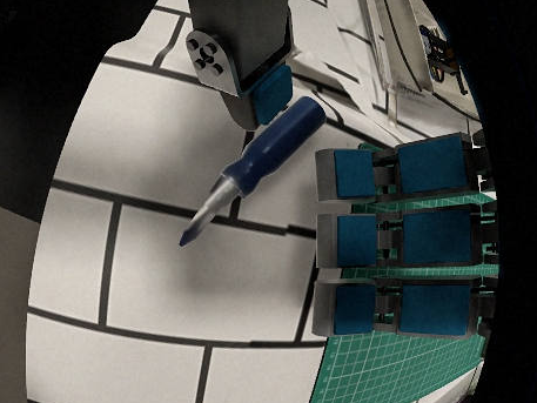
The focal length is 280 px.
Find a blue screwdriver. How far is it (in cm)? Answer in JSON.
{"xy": [290, 139], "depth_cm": 13.0}
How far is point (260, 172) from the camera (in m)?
0.129
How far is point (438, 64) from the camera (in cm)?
23.7
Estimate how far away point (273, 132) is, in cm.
13.0
